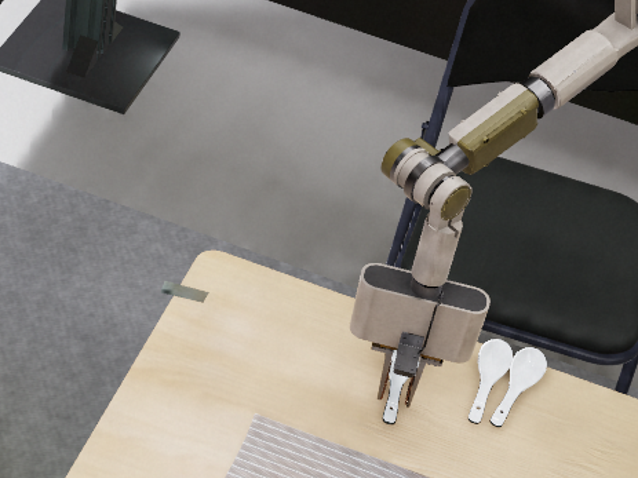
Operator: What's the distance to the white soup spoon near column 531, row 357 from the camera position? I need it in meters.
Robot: 2.15 metres
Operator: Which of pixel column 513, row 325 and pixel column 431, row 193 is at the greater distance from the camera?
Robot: Pixel column 513, row 325
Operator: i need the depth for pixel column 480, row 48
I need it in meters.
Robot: 2.59 metres
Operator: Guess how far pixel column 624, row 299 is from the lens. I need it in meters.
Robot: 2.52 metres
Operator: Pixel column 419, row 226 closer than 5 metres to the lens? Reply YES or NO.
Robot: YES
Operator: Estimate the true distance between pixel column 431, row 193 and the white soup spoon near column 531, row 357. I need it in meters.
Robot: 0.39 metres
